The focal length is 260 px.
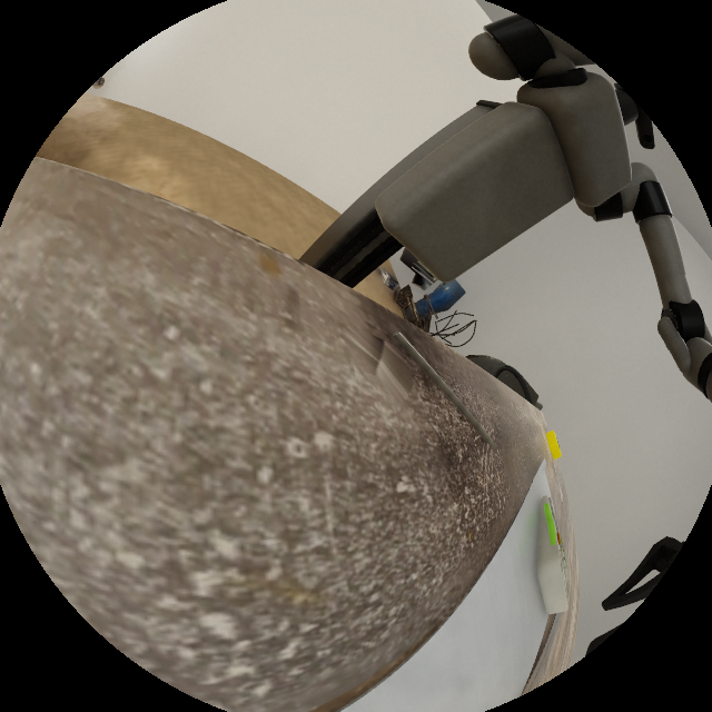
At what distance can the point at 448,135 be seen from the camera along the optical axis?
314 mm

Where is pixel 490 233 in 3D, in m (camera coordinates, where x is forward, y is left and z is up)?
(0.308, -0.190, 0.175)

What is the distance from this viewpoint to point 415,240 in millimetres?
319

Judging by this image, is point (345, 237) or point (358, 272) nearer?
point (345, 237)

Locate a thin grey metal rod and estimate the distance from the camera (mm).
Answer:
(425, 366), 145 mm

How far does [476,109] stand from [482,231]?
27.3 cm

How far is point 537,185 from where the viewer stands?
0.236 metres

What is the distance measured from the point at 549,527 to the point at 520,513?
8.7 centimetres

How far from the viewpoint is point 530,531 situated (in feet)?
0.567

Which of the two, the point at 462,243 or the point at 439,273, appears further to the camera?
the point at 439,273

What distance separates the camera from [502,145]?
20.0cm

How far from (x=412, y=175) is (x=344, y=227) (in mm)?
194

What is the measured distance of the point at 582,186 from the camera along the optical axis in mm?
209

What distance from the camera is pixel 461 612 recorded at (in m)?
0.068

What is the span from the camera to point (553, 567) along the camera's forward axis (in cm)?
13.5

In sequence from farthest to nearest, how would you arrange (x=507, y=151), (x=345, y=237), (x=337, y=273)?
(x=337, y=273) > (x=345, y=237) > (x=507, y=151)

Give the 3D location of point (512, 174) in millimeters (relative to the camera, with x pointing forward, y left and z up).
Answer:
(229, -196, 228)

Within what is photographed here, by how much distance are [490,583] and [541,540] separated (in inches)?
6.63
